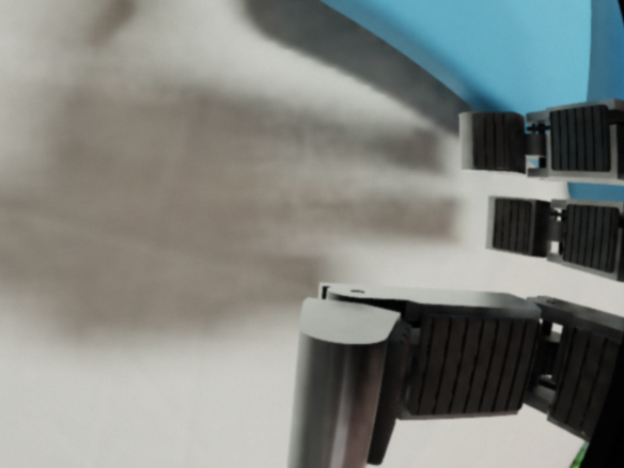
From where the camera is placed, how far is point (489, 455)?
0.888 ft

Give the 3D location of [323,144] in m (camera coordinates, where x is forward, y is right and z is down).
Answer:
(0.162, 0.005, -0.036)

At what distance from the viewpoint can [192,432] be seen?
0.518ft

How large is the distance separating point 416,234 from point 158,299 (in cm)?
12.0

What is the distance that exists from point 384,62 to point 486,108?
4.8cm

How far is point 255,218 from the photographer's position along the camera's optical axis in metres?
0.155

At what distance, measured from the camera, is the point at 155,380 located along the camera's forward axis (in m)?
0.147

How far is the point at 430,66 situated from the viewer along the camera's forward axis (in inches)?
5.29

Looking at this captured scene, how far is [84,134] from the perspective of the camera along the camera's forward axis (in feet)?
0.402

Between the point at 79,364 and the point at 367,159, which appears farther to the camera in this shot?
the point at 367,159

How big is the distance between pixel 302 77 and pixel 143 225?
84 mm

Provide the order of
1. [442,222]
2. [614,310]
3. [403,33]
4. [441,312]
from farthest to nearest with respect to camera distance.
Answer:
[614,310] > [442,222] > [403,33] > [441,312]

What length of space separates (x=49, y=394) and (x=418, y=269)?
0.176m

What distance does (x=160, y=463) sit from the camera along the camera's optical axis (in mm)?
153

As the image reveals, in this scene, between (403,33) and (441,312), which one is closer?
(441,312)

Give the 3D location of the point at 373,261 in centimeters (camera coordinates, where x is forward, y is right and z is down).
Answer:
(18.2, 2.8, 1.2)

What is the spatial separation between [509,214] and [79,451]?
0.208 metres

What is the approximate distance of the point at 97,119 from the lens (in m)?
0.124

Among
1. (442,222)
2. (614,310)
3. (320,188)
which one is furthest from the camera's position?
(614,310)

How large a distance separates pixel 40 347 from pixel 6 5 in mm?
132

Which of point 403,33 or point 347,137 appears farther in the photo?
point 347,137

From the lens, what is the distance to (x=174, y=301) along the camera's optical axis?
14.6cm

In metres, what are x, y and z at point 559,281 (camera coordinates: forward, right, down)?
(0.260, 0.183, 0.027)
